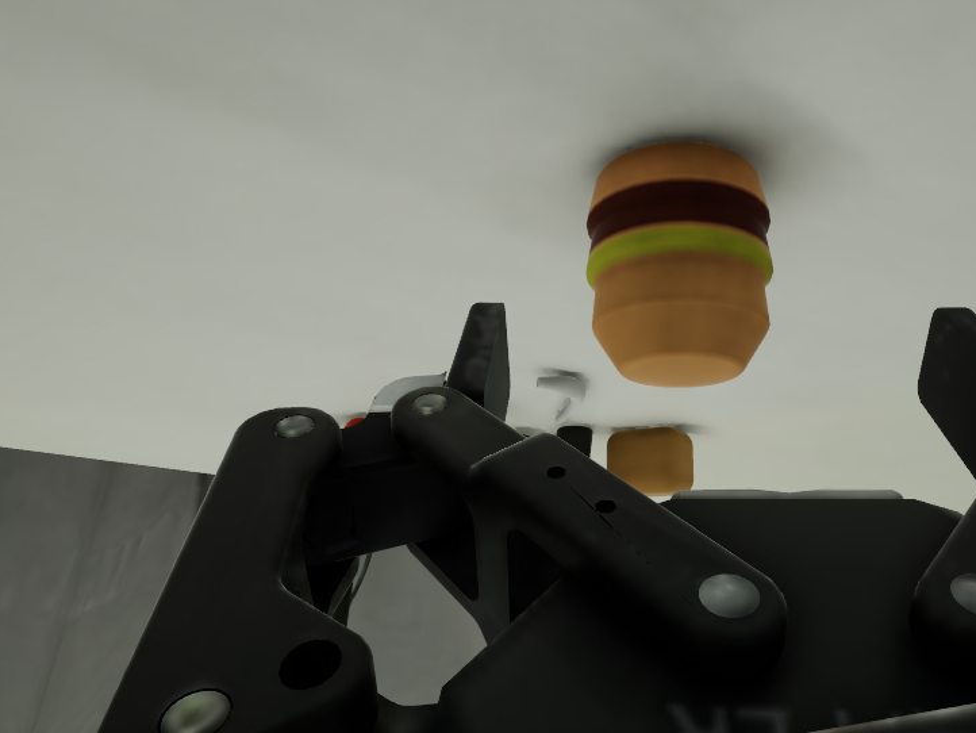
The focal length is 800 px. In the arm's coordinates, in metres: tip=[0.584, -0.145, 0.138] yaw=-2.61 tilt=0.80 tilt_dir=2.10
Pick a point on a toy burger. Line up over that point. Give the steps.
Toy burger: pixel (684, 246)
Where the gripper would land: (701, 87)
Offset right in the picture ≈ -0.002 m
Offset up in the picture ≈ -0.022 m
Picture right, in the arm's axes = (cos(yaw), sin(yaw)) = (cos(-2.61), sin(-2.61)) = (-0.862, -0.507)
Picture up, in the arm's axes = (-sin(yaw), cos(yaw)) = (0.507, -0.862)
Move = offset right * picture right + offset up * picture up = -0.002 * (-0.862, -0.507) + (-0.022) * (0.507, -0.862) = (-0.009, 0.020) m
Target = tip + move = (0.584, -0.145) + (-0.009, 0.020) = (0.575, -0.125) m
Length of the move = sqrt((-0.009)^2 + 0.020^2) = 0.022 m
Lined up before the move (within 0.02 m)? 0.022 >= 0.02, so no
